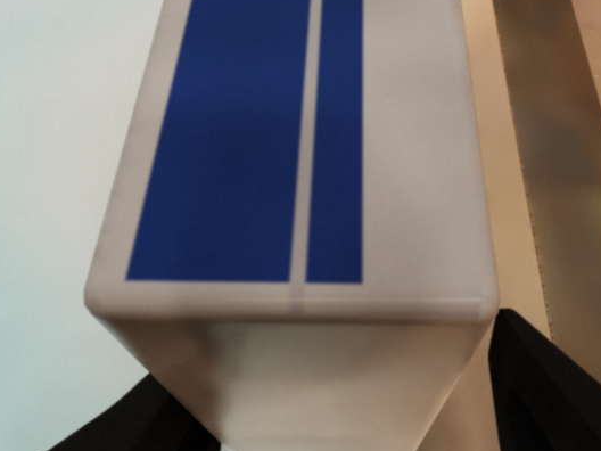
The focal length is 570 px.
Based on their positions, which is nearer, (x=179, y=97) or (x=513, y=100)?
(x=179, y=97)

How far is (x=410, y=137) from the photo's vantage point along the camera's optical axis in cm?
6.0

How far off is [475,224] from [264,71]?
3.0 cm

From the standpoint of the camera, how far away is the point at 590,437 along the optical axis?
2.63 inches

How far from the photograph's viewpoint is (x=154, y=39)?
0.071 metres

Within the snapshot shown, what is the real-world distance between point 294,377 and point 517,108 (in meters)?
0.161

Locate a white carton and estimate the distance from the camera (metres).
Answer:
[357, 231], 0.054 metres

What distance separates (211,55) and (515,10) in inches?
7.60

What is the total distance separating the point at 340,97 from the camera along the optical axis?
0.063m

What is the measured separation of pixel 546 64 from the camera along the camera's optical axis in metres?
0.206

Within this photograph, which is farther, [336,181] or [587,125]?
[587,125]

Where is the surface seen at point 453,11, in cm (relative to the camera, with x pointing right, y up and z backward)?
(1.9, 2.7, -7.0)

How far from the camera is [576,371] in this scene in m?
0.081

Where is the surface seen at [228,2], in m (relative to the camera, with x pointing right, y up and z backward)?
(-0.009, 0.028, -0.073)

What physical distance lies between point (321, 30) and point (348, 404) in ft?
0.162

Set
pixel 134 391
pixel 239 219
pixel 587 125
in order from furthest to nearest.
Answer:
pixel 587 125 > pixel 134 391 > pixel 239 219

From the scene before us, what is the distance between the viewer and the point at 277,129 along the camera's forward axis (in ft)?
0.202

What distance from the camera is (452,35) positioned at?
0.067 meters
